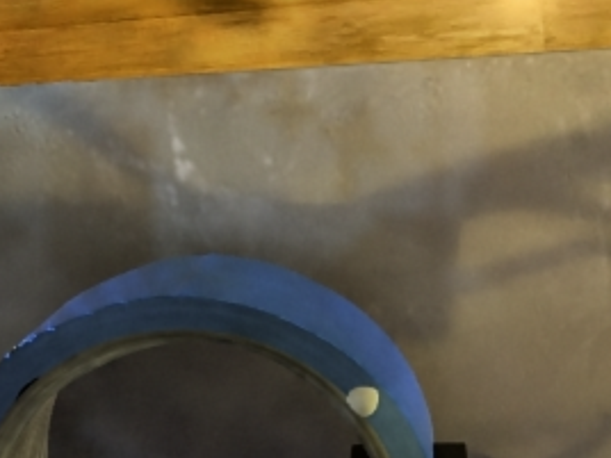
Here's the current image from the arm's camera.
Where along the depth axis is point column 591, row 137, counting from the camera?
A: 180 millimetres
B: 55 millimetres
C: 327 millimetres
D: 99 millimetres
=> A
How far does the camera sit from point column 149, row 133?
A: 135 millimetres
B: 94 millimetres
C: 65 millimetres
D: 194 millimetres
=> D
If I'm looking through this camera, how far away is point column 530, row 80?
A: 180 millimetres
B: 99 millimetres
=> A
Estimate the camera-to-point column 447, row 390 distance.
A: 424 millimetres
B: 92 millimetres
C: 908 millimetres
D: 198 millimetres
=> D
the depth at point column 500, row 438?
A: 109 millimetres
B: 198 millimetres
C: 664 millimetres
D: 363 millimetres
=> B
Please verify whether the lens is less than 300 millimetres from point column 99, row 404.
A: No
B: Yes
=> B
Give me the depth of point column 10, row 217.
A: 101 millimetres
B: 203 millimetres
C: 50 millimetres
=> B
